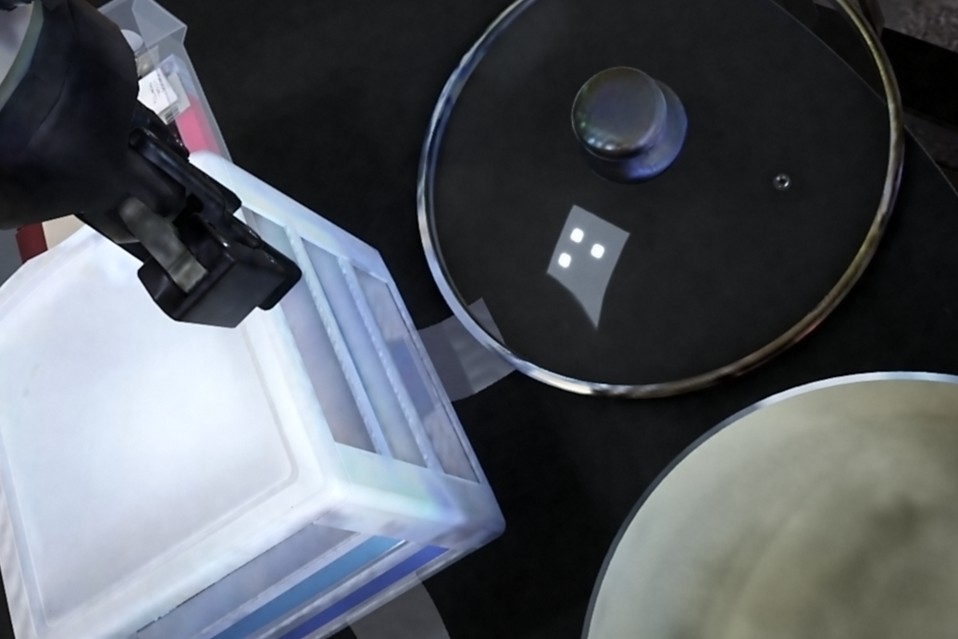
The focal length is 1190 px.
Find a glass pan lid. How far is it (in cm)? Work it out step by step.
Location: (601, 216)
Opposite edges: (435, 280), (886, 54)
Size in pixels = sqrt((886 - 435)^2 + (280 - 54)^2) = 504 px
Physical size ≈ 27.2 cm
Distance from the camera = focal length * physical size / size in pixels = 1190 * 27.2 / 504 = 64.2 cm
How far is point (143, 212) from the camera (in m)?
0.367
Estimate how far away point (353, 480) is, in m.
0.508
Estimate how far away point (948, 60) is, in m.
1.289
